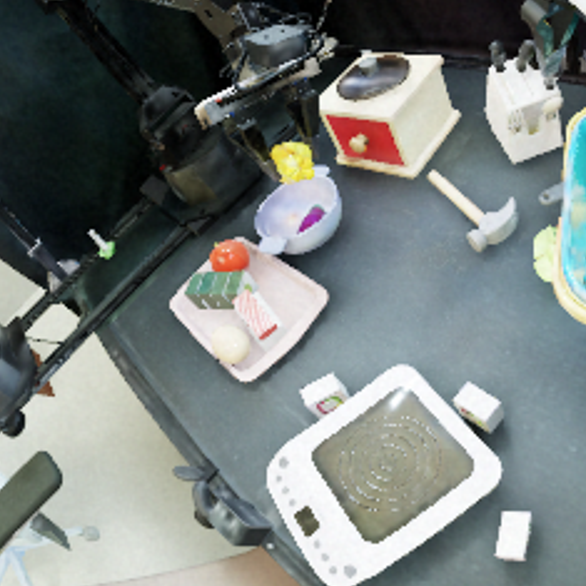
i need the depth for the bowl at (288, 213)
Report lengths in cm. A rough figure will do. Just the number.
Answer:
70
Say the depth of the point at (233, 335). Report lengths in cm. A rough figure will do. Just the number.
Answer:
57
Can you estimate how far the bowl at (288, 213) is from the white stove at (402, 435), in cm? A rough figure will do. Just the number.
Answer:
39
The white stove at (402, 435) is how far from the camera, in cm? A rough figure will do. Just the number.
Answer:
42
